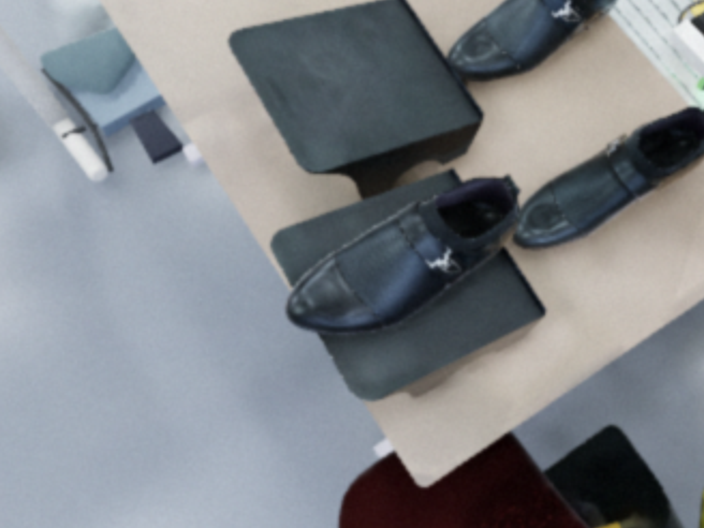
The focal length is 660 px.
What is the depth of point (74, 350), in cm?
170.2
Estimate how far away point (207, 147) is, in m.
0.871
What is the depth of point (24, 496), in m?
1.602
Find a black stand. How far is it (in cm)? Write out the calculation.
Pixel: (363, 91)
Edge pixels: (316, 13), (408, 169)
Span in pixels = sqrt((408 - 316)**2 + (169 - 13)**2) = 181 px
Actual span ~ 22.5 cm
Depth = focal length * actual span / span in pixels = 660 * 22.5 / 181 = 82.0 cm
